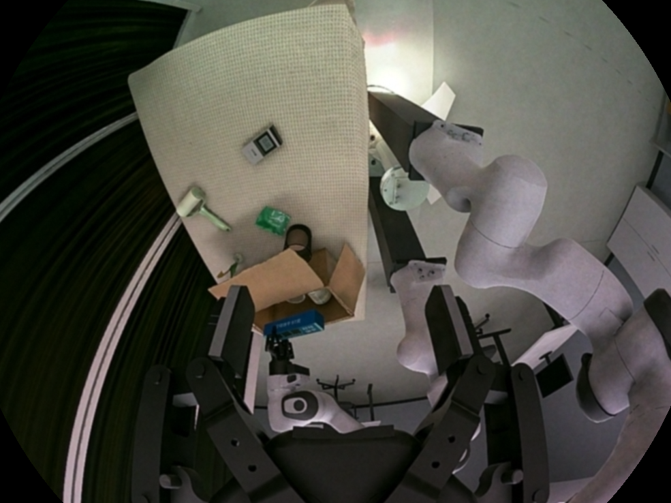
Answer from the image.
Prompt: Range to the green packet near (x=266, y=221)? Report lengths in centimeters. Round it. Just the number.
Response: 76

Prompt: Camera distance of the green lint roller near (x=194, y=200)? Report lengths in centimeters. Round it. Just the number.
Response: 65

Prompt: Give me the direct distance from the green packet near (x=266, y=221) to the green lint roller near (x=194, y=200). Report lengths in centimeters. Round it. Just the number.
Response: 23

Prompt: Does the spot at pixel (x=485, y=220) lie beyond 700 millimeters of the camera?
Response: no

